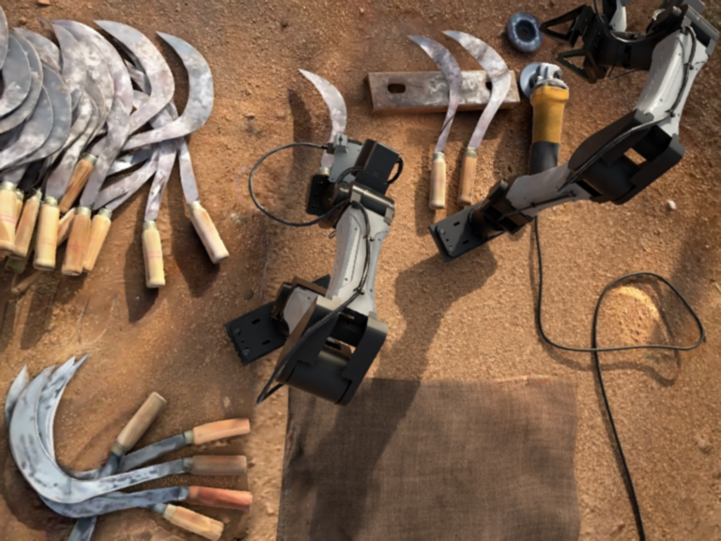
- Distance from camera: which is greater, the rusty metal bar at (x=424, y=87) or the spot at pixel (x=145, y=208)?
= rusty metal bar at (x=424, y=87)
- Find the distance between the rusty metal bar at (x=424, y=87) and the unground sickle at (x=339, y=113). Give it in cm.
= 21.2
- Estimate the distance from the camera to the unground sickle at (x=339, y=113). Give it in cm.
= 120.0
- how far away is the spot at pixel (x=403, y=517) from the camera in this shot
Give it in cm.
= 116.0
